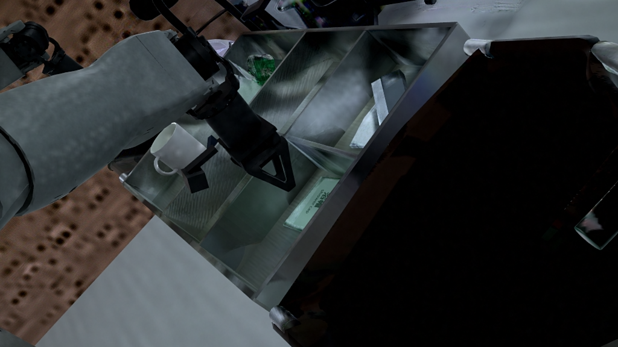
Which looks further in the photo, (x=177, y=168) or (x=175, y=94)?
(x=177, y=168)

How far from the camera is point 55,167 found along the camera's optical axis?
0.538 metres

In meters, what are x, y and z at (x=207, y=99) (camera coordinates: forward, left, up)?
(0.836, 0.133, 0.098)

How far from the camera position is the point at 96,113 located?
58.5 cm

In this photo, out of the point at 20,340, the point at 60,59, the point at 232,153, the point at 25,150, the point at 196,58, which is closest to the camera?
the point at 25,150

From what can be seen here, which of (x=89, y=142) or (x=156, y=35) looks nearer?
(x=89, y=142)

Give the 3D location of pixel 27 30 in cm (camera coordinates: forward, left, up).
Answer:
(129.0, 56.8, 28.9)

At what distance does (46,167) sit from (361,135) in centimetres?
53.6

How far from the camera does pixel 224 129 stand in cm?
82.2

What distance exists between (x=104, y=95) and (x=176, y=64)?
0.428 feet

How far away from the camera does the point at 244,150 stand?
0.815 metres

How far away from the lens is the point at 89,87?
59.7 centimetres

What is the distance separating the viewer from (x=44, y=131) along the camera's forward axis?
53.2 centimetres

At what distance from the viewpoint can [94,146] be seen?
1.901 feet

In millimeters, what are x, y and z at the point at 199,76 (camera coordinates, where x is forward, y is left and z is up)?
(744, 128, 113)

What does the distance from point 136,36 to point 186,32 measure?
0.318 feet

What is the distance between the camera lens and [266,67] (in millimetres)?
1300

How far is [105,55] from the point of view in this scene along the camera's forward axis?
0.653m

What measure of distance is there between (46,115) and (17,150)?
0.040 meters

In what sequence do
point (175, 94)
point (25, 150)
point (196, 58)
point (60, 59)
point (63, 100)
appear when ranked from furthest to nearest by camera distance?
point (60, 59) → point (196, 58) → point (175, 94) → point (63, 100) → point (25, 150)

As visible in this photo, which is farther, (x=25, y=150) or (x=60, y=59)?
(x=60, y=59)

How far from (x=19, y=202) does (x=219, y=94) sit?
361mm

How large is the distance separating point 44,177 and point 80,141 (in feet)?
0.156
